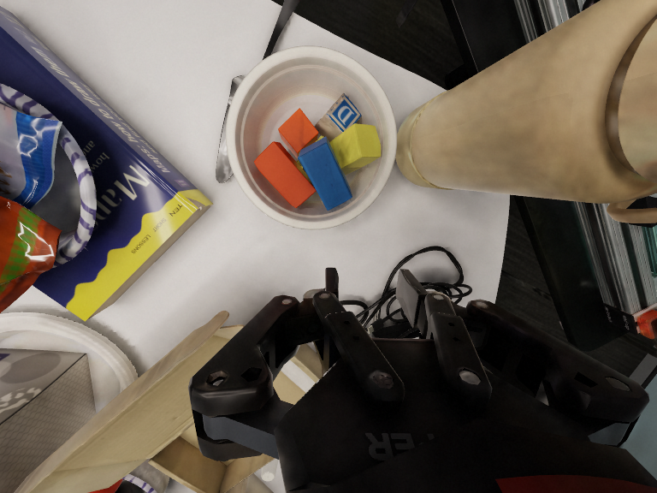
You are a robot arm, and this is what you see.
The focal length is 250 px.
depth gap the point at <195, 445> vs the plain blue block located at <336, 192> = 0.148 metres.
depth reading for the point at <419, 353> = 0.091 metres.
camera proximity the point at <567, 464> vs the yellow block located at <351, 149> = The point at <567, 464>.
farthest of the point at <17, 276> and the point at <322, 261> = The point at <322, 261>.
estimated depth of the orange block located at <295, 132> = 0.241 metres.
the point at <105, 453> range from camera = 0.284 metres.
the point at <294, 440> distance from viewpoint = 0.060 metres.
